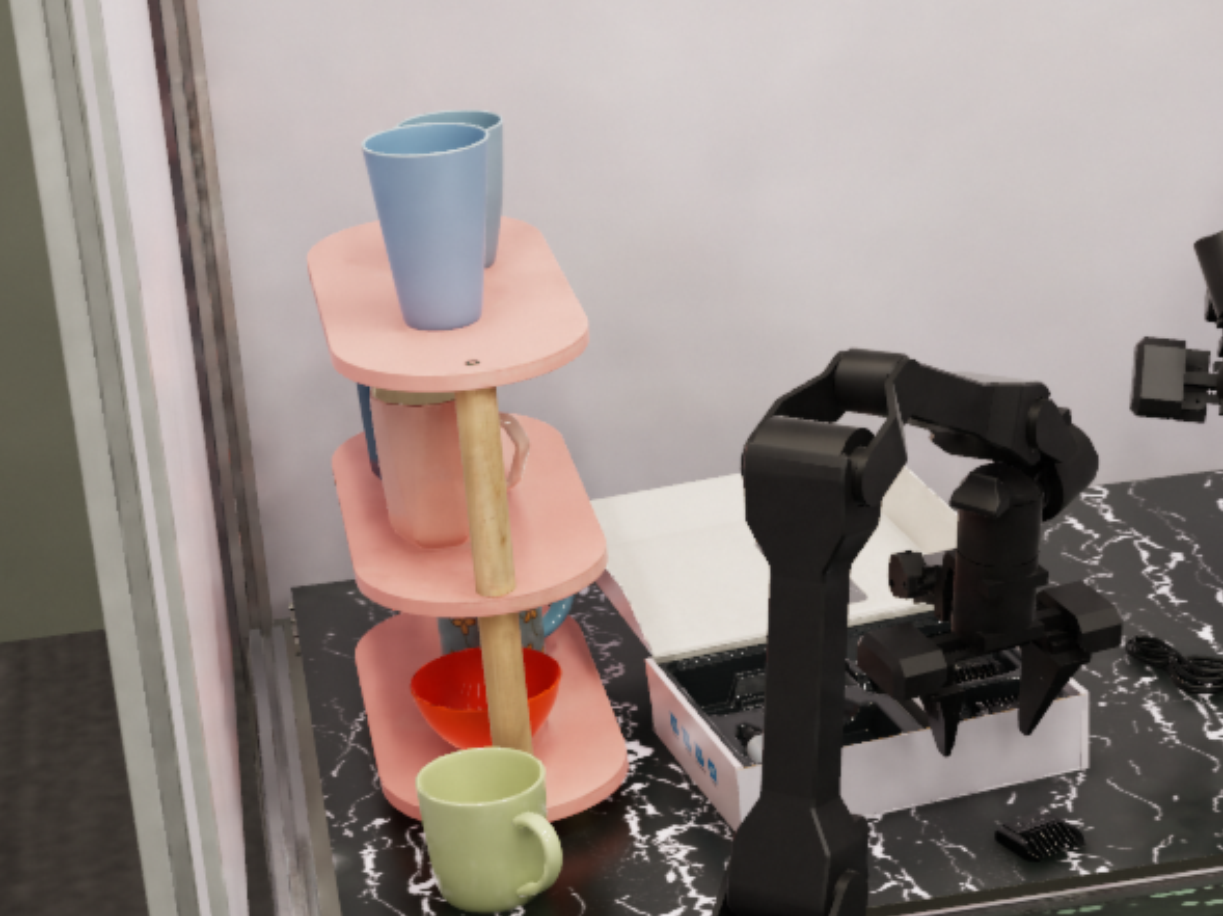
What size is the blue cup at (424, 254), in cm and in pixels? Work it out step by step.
True size ≈ 14.8 cm
Endpoints: (424, 122), (424, 329)
Apparent size = 329 − 122 = 207 px
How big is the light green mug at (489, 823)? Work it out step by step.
True size ≈ 11.8 cm
Endpoints: (474, 747), (506, 909)
Apparent size = √((506 − 474)² + (909 − 747)²) = 165 px
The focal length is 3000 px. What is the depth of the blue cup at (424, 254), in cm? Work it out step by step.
Distance = focal length × true size ÷ apparent size = 3000 × 14.8 ÷ 207 = 214.5 cm
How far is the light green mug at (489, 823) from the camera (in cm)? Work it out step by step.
Distance = focal length × true size ÷ apparent size = 3000 × 11.8 ÷ 165 = 214.5 cm
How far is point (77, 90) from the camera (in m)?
1.404
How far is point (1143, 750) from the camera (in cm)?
225.4
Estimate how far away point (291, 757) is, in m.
2.353
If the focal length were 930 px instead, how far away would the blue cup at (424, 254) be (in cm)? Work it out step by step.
Distance = focal length × true size ÷ apparent size = 930 × 14.8 ÷ 207 = 66.5 cm
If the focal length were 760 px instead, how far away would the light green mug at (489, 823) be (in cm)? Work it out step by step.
Distance = focal length × true size ÷ apparent size = 760 × 11.8 ÷ 165 = 54.4 cm
